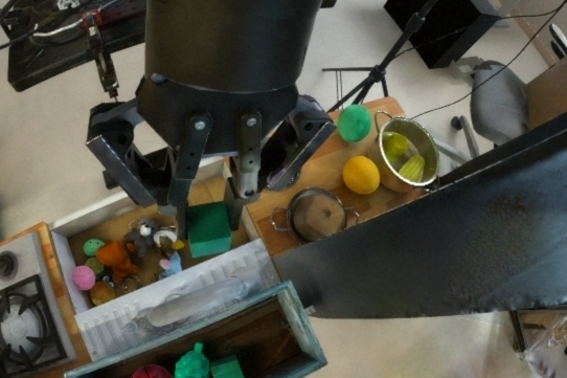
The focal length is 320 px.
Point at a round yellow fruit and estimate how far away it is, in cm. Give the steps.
Pixel: (367, 179)
Endpoints: (361, 156), (361, 193)
Size in the image = 193 - 156 = 37 px
True size: about 6.2 cm
Depth = focal length * true size / size in the image = 320 * 6.2 / 37 = 53.6 cm
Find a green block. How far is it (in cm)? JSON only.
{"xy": [201, 235], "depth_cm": 21.6}
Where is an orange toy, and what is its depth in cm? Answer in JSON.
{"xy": [118, 254], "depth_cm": 49.6}
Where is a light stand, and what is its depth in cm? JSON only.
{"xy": [414, 25], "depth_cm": 65.0}
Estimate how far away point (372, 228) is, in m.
0.20
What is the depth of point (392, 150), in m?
0.56
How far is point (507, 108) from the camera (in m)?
0.81
